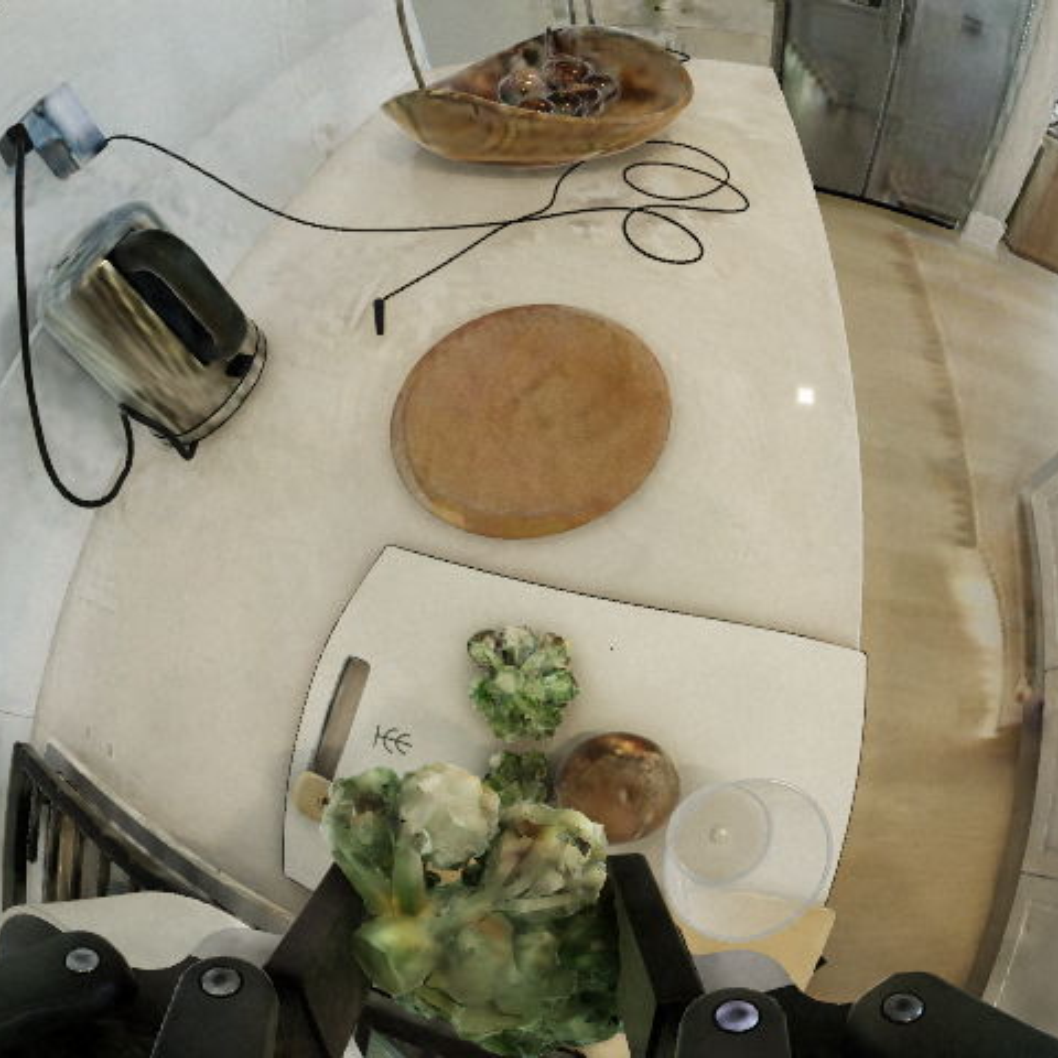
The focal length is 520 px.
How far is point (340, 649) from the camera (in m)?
0.286
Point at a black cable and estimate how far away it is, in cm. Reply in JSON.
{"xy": [380, 305], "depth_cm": 39.4}
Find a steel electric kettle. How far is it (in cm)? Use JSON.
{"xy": [142, 274], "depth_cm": 25.7}
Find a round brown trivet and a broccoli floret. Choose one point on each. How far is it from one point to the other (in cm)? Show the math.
Round brown trivet: pixel (569, 393), depth ≈ 33.6 cm
Broccoli floret: pixel (534, 682), depth ≈ 23.7 cm
Gap across the image ≈ 16.2 cm
Depth gap = 33.6 − 23.7 = 9.9 cm
Straight-line distance = √(gap across the image² + depth gap²) = √(16.2² + 9.9²) = 19.0 cm
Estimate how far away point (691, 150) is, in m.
0.453
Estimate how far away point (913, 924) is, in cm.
78.3
